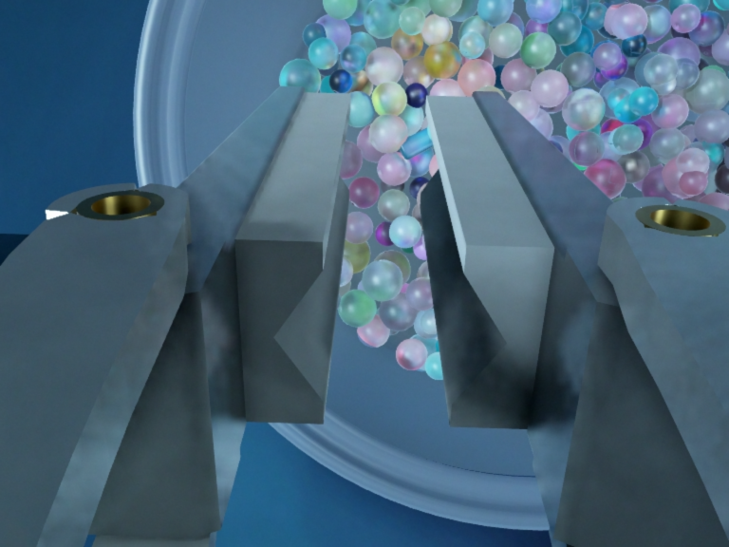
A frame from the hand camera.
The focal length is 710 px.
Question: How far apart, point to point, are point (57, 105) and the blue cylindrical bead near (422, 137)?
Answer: about 10.4 centimetres

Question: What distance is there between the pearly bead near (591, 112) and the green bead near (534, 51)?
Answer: about 1.9 centimetres

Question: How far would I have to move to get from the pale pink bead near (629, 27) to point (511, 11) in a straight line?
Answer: about 2.7 centimetres

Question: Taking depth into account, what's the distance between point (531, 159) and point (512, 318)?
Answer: about 2.5 centimetres

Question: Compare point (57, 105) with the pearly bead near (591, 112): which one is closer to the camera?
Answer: the pearly bead near (591, 112)

